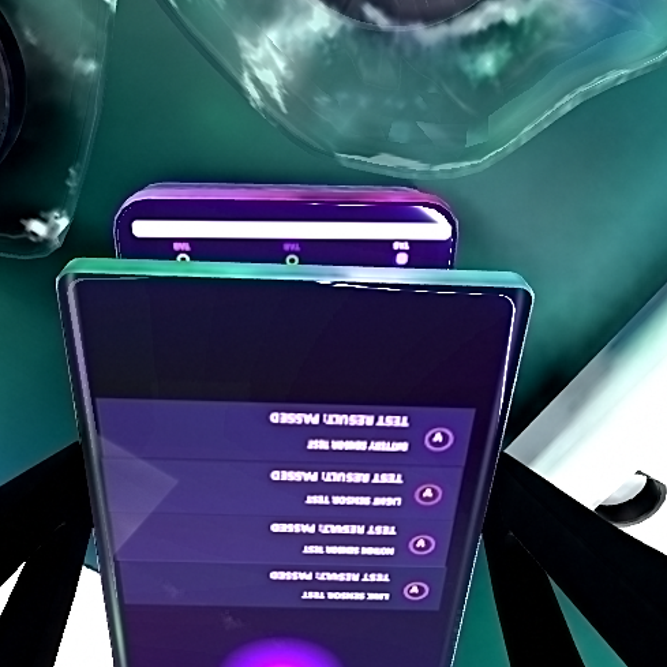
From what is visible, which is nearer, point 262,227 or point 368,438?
point 368,438

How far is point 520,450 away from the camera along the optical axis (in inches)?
7.57

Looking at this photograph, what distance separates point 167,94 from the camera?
0.142 metres

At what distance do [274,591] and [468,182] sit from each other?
106mm

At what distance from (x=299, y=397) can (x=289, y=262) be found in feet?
0.136

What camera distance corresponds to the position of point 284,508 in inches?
4.45

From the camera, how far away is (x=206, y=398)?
10.1 cm

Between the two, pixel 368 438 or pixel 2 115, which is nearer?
pixel 368 438

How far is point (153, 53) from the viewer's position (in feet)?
0.452

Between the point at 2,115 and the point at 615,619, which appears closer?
the point at 615,619

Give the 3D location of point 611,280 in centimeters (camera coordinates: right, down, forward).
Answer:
(7.7, -1.5, 17.3)

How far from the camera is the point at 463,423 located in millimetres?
106

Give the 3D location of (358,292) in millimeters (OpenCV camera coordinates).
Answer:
(4, -6, 93)

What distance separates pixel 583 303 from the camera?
17.7cm

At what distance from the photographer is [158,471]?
108 millimetres

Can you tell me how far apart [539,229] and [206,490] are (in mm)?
110

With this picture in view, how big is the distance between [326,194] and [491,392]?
0.180ft
